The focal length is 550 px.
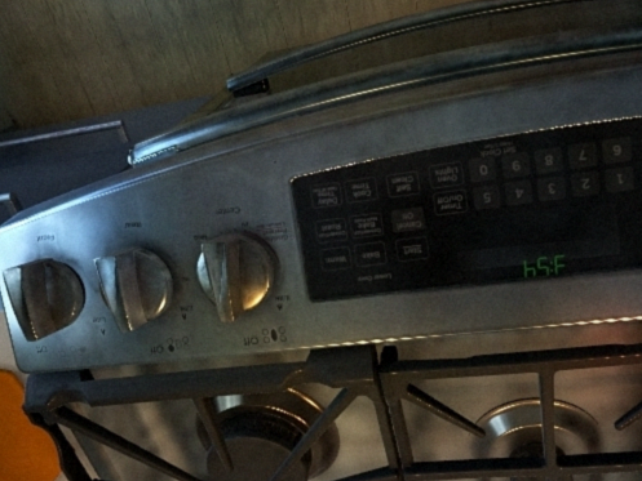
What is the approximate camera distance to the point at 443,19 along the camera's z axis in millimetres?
691

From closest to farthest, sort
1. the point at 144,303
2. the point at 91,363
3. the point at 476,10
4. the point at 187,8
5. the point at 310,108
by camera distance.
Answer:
the point at 144,303 → the point at 91,363 → the point at 310,108 → the point at 476,10 → the point at 187,8

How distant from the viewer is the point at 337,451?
1.696 feet

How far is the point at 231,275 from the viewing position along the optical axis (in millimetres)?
341

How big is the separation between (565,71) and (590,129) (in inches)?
1.50

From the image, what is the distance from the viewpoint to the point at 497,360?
1.145 feet

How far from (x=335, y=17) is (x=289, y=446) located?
0.94 meters

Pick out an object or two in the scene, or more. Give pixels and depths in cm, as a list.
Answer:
- range knob [36,311]: 37.5 cm
- drawer [63,134]: 97.0 cm

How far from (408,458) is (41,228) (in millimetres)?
314

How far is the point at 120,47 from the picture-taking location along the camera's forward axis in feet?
4.08

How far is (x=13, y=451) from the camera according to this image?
1.710ft

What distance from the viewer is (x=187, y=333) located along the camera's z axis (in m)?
0.39

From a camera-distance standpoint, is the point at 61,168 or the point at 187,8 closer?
the point at 61,168

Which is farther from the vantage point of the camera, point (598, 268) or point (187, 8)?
point (187, 8)

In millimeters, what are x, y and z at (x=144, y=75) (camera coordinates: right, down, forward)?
(-406, -381, 1269)

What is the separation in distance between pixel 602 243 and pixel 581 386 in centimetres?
17.1

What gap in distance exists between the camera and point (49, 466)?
524 millimetres

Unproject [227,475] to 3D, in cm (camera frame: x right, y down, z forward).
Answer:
(-8.1, 20.6, 48.9)
